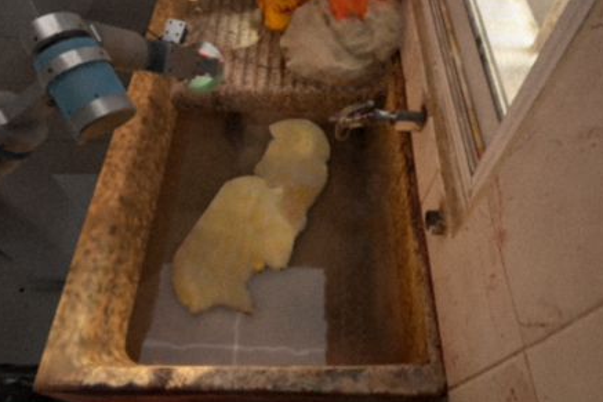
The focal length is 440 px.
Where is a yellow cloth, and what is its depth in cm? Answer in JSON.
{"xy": [226, 228], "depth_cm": 75.5}
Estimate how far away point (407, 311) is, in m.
0.660
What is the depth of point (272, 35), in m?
0.957
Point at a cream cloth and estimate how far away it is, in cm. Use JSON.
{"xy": [377, 35], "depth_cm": 81.2}
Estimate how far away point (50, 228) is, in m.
0.964
